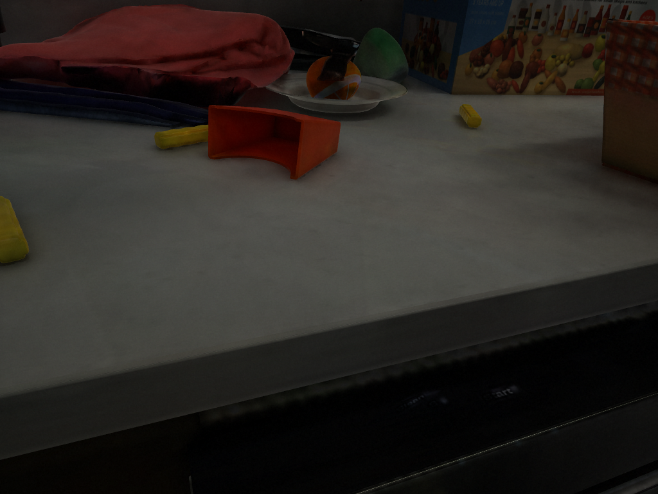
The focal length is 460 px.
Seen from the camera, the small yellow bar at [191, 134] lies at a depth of 34 centimeters.
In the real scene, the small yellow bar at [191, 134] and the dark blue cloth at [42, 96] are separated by 16 centimeters, point to point.
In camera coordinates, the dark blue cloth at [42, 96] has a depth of 40 centimeters.
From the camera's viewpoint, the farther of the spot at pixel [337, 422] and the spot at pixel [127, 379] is the spot at pixel [337, 422].
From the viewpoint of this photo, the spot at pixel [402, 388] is 22 centimeters away.
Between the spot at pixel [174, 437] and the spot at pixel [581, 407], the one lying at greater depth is the spot at pixel [581, 407].
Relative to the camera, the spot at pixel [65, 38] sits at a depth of 52 centimeters.
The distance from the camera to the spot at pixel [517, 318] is 20 centimeters.
